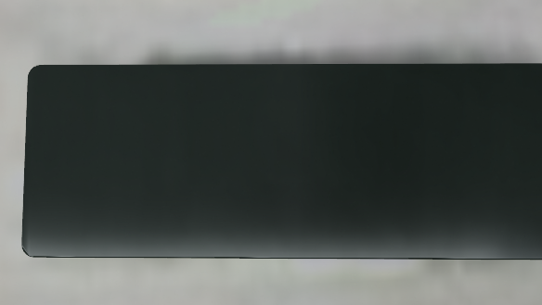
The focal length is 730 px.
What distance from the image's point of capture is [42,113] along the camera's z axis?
8.3 centimetres

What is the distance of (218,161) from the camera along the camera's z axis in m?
0.082

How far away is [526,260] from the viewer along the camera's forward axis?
0.081m

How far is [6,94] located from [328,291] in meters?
0.043

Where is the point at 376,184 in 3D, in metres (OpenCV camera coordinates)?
(0.012, 0.004, 0.082)

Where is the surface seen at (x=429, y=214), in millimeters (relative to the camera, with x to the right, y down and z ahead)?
(18, 7, 81)

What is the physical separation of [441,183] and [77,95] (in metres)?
0.042

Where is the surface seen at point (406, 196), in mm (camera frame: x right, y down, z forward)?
(15, 5, 81)

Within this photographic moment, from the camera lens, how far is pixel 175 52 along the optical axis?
0.083 metres

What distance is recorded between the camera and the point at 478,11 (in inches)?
3.28

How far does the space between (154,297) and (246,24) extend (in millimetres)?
33

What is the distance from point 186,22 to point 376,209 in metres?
0.030

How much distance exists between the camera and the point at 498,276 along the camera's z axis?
3.18 inches

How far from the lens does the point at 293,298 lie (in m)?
0.081

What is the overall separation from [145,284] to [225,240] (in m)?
0.010

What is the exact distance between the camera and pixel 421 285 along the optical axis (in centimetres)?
8.1

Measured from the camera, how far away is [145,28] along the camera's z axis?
0.274 ft
